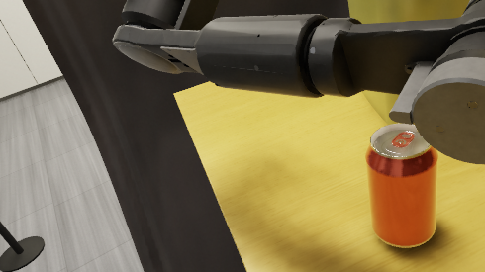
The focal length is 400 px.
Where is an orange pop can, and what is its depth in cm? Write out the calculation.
Pixel: (409, 220)
Endpoints: (368, 185), (437, 185)
Span in pixels = 437 − 368 = 69 px
True span ≈ 6.1 cm
Distance = focal length × true span ÷ span in pixels = 400 × 6.1 ÷ 69 = 35.4 cm
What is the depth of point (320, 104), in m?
0.668
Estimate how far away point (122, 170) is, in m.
1.153
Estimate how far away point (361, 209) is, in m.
0.450
